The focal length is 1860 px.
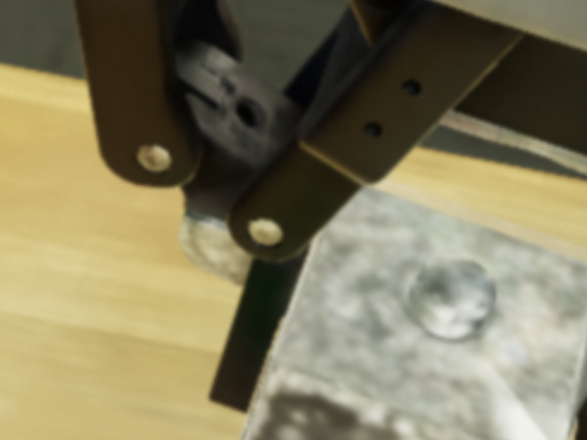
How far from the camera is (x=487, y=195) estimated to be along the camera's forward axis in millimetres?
563

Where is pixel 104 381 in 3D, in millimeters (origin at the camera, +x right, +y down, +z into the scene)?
(-49, 42, 481)

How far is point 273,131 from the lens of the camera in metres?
0.27

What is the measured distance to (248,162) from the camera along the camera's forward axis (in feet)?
0.86

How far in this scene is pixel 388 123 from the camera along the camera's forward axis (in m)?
0.24

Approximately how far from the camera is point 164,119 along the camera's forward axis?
0.25m

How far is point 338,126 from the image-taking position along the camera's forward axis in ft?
0.78

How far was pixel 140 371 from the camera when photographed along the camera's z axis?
48.6 cm

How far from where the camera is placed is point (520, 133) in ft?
0.79

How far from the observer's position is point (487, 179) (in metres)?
0.57
